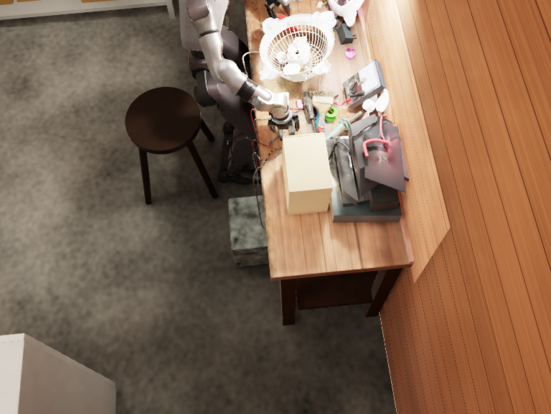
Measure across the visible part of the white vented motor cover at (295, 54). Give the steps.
Physical size ≈ 7.9 cm
Opposite edges: (287, 53), (309, 58)
Size in the image = sqrt((309 - 287)^2 + (58 - 53)^2) = 23 px
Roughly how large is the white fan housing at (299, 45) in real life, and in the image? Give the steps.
Physical size ≈ 25.7 cm
Opposite edges: (260, 45), (332, 46)
Size in the image = sqrt((332 - 260)^2 + (46 - 45)^2) = 72 px
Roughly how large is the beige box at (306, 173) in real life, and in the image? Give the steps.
Physical size ≈ 24.2 cm
Opposite edges: (302, 134), (311, 212)
Size in the image = sqrt((311 - 302)^2 + (212 - 134)^2) = 79 px
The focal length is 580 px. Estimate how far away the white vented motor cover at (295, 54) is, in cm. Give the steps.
Distance = focal length * physical size / size in the image = 580 * 7.9 / 23 = 199.2 cm
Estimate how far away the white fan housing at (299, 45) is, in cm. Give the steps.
Distance = focal length * physical size / size in the image = 580 * 25.7 / 72 = 207.0 cm
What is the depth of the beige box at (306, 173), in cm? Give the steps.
Distance = focal length * physical size / size in the image = 580 * 24.2 / 79 = 177.7 cm
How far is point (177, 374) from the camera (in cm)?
231.0
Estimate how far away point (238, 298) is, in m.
2.434
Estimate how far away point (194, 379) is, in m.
2.300
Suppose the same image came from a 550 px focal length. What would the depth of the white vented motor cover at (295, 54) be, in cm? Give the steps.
Distance = focal length * physical size / size in the image = 550 * 7.9 / 23 = 188.9 cm
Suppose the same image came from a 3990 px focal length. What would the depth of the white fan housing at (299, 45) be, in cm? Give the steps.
Distance = focal length * physical size / size in the image = 3990 * 25.7 / 72 = 1424.2 cm
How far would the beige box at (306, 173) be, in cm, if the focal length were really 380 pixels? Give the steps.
Distance = focal length * physical size / size in the image = 380 * 24.2 / 79 = 116.4 cm
